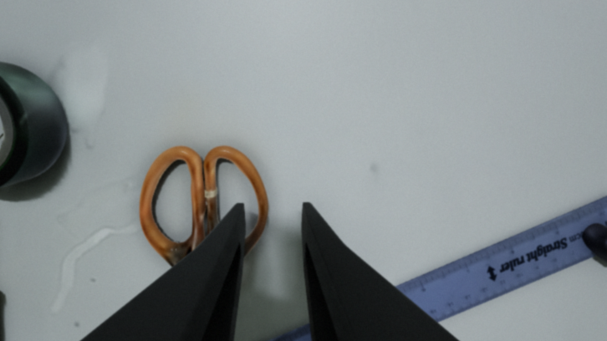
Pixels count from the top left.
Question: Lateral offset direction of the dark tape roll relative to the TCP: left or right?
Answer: Left

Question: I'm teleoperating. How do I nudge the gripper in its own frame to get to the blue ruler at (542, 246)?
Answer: Right: 14 cm; down: 4 cm; forward: 1 cm

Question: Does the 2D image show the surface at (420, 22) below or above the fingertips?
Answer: Above

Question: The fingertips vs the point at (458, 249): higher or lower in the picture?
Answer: Higher

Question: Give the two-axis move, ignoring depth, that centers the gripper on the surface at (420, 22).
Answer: Right: 7 cm; up: 7 cm

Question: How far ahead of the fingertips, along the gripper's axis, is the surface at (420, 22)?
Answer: About 6 cm

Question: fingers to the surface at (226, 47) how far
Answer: About 8 cm

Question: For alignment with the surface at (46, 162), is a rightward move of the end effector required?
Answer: No

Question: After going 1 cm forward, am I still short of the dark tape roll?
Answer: Yes

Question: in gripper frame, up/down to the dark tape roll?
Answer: Up: 3 cm

